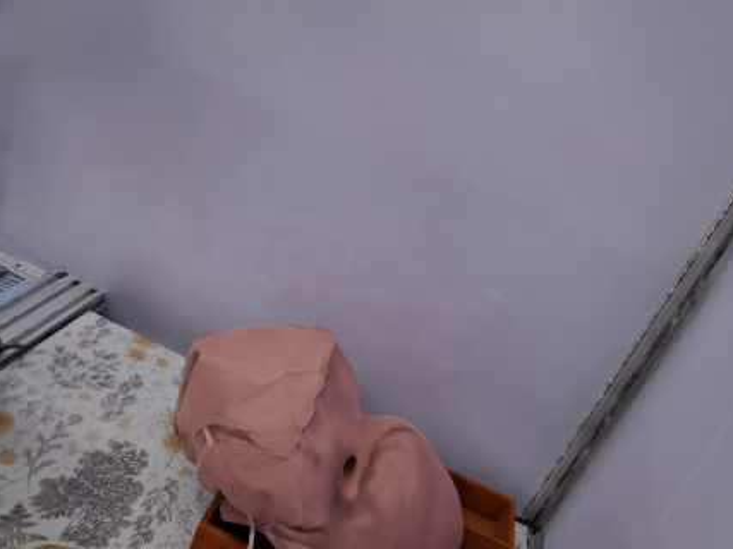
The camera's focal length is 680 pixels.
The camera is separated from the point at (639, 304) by 86.4 cm.
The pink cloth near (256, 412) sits 62.9 cm from the camera.
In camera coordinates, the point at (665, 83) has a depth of 76.7 cm.
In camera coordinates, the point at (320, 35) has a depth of 83.5 cm.
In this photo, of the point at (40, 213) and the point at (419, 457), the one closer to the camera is the point at (419, 457).
